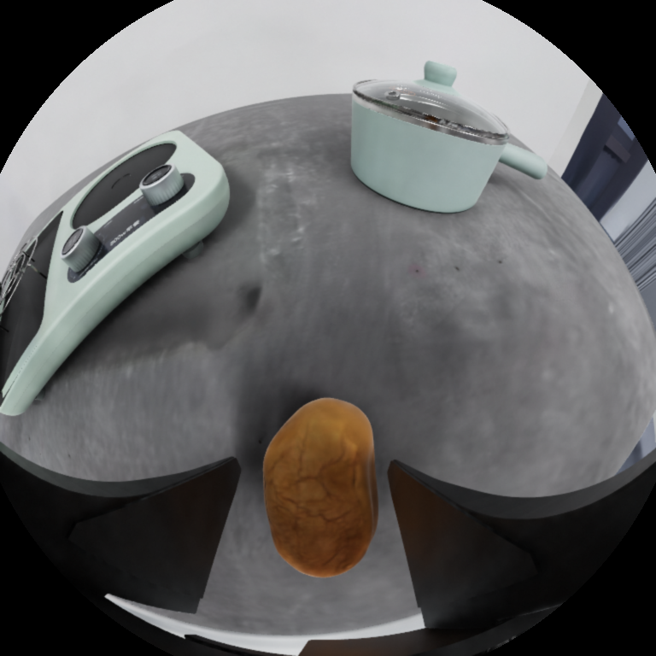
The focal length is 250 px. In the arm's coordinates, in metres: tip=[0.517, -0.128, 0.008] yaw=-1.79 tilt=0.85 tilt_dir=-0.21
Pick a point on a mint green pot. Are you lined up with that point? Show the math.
Mint green pot: at (441, 164)
Spot straight below the gripper: (315, 461)
Offset right in the picture ≈ 0.099 m
Offset up in the picture ≈ 0.201 m
Picture right, in the arm's axes = (cos(yaw), sin(yaw)) = (cos(-1.79), sin(-1.79)) = (-0.217, -0.976)
Picture up, in the arm's axes = (-sin(yaw), cos(yaw)) = (0.976, -0.217)
Move = offset right × picture right + offset up × picture up = 0.099 × (-0.217, -0.976) + 0.201 × (0.976, -0.217) = (0.175, -0.140) m
Target = tip + move = (0.517, -0.128) + (0.175, -0.140) = (0.692, -0.268) m
Length of the move = √(0.175² + (-0.140)²) = 0.224 m
Lined up (within 0.02 m)? 0.224 ≥ 0.02, so no
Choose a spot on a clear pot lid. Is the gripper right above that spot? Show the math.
Clear pot lid: at (430, 90)
Spot straight below the gripper: (315, 461)
Offset right in the picture ≈ 0.093 m
Offset up in the picture ≈ 0.250 m
Picture right, in the arm's axes = (cos(yaw), sin(yaw)) = (cos(-1.79), sin(-1.79)) = (-0.217, -0.976)
Picture up, in the arm's axes = (-sin(yaw), cos(yaw)) = (0.976, -0.217)
Move = offset right × picture right + offset up × picture up = 0.093 × (-0.217, -0.976) + 0.250 × (0.976, -0.217) = (0.224, -0.145) m
Target = tip + move = (0.517, -0.128) + (0.224, -0.145) = (0.741, -0.273) m
Length of the move = √(0.224² + (-0.145)²) = 0.267 m
Lined up (within 0.02 m)? 0.267 ≥ 0.02, so no
